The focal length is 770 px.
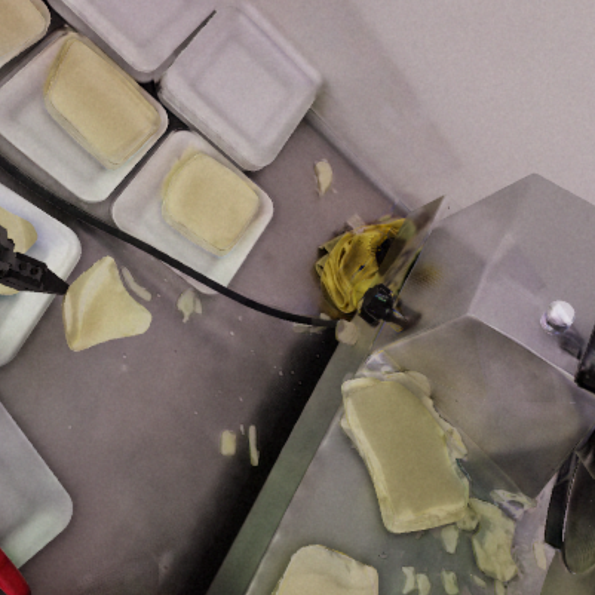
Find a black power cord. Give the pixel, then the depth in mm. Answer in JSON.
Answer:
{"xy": [296, 318], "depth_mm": 795}

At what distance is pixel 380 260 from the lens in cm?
92.7

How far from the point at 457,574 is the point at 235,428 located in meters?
0.265

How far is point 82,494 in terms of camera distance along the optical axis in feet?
2.403

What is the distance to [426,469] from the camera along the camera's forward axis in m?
0.756

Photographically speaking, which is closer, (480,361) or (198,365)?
(480,361)

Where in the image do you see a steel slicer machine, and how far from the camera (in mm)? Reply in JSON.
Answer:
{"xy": [497, 270], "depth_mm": 696}

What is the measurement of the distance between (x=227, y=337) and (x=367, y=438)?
196 millimetres

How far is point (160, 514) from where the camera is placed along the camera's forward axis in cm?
76.7

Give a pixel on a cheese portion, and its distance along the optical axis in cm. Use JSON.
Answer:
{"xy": [114, 135], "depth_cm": 78.9}

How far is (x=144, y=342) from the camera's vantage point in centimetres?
78.8

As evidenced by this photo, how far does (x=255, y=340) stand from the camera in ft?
2.802

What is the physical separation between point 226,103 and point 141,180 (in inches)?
5.54

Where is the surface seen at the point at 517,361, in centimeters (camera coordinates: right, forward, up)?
(19.3, 67.2, -5.6)

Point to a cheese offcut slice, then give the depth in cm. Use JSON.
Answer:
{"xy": [107, 304], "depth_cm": 64.7}

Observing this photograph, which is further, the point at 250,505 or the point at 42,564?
the point at 250,505

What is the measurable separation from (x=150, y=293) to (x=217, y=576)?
0.280 m

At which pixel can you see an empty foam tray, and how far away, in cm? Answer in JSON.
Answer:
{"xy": [215, 63], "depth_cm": 86.2}

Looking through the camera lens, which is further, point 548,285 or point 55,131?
point 55,131

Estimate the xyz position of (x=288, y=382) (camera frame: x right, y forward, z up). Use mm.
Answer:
(-9, 866, -93)

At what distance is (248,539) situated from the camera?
0.716 metres

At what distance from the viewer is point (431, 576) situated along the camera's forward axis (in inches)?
29.43
